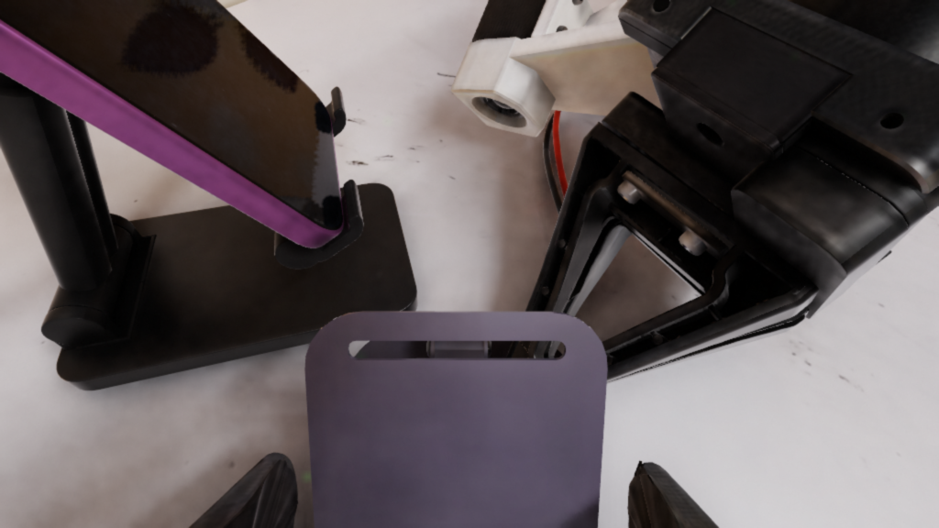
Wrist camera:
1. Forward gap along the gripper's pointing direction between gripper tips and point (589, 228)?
Roughly 5.3 centimetres
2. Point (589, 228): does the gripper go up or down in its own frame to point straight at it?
Up
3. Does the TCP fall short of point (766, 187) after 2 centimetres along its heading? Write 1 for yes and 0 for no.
0
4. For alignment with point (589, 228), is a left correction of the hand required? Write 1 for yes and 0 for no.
0
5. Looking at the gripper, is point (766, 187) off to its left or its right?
Right
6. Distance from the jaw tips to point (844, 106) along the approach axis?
Roughly 0.8 centimetres
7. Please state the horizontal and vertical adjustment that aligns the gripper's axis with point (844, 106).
Right: 5.8 centimetres, up: 7.7 centimetres
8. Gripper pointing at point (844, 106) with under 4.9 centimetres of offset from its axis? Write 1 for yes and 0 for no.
0
